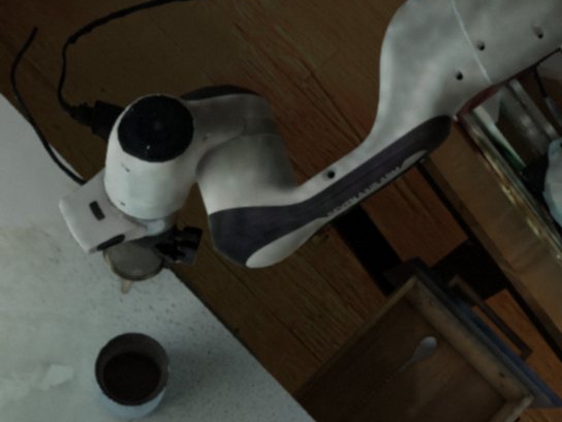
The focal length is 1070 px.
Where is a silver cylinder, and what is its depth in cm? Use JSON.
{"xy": [127, 390], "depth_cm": 131.1}
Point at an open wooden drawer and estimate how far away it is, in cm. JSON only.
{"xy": [457, 387], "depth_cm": 171.1}
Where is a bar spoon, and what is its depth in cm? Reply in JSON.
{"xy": [427, 342], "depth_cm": 171.5}
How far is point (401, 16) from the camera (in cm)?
99.5
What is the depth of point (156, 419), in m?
1.312
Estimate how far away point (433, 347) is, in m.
1.714
